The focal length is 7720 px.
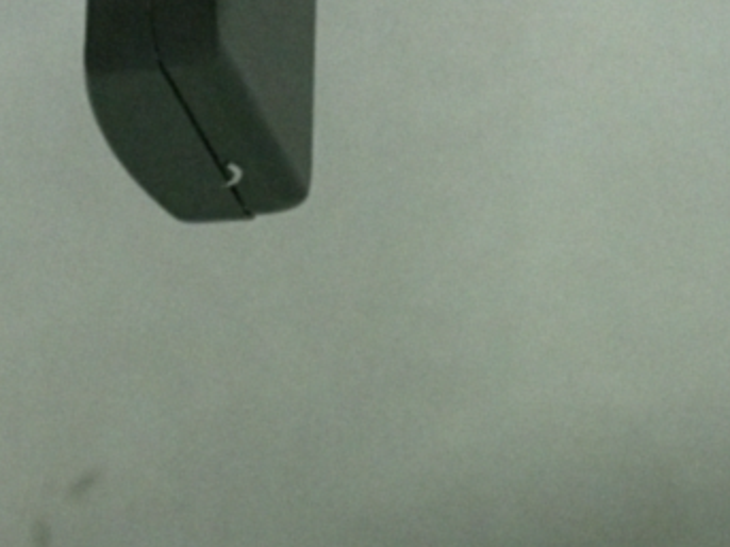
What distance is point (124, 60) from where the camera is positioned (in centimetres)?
61.2

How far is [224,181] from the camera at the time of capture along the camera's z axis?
0.632 m

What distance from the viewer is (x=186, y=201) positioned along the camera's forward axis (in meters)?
0.636

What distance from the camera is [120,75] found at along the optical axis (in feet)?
2.014

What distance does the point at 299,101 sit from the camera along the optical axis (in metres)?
0.639

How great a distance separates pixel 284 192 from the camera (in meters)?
0.636

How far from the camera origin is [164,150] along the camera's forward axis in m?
0.627

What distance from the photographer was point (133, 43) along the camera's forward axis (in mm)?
611
